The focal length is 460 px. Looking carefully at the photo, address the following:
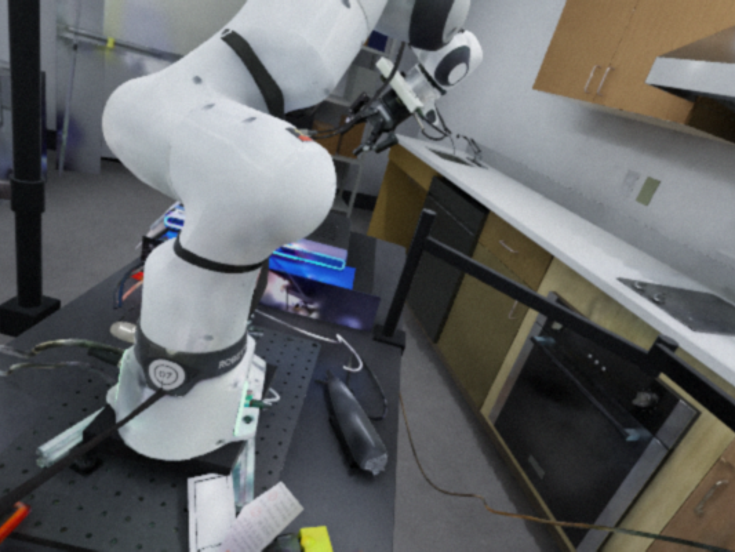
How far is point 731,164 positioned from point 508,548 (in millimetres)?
1588

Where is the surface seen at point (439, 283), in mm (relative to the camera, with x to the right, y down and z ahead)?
(363, 39, 2293)

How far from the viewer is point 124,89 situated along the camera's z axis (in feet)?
1.461

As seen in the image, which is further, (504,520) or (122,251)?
(122,251)

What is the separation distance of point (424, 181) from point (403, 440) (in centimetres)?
148.4

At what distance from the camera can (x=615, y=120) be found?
2159mm

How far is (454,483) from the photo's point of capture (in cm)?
166.7

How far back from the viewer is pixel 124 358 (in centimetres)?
53.9

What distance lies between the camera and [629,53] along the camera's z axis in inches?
67.14

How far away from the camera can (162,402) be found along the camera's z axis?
503mm

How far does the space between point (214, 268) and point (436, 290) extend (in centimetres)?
194.3

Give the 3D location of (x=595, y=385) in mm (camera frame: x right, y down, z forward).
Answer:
(682, 329, 1341)

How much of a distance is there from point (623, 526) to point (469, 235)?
4.097 ft

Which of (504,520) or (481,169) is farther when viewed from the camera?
(481,169)

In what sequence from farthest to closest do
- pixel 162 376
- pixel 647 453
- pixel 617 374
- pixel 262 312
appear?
1. pixel 617 374
2. pixel 647 453
3. pixel 262 312
4. pixel 162 376

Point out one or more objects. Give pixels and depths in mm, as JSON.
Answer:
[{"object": "dark grey power adapter", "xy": [356, 447], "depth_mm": 644}, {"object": "drawer", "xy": [505, 244], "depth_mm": 1864}, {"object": "cupboard door", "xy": [480, 309], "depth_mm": 1975}, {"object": "oven door", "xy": [584, 434], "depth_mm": 1357}]

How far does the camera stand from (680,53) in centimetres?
129.9

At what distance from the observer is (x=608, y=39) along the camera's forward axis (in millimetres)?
1809
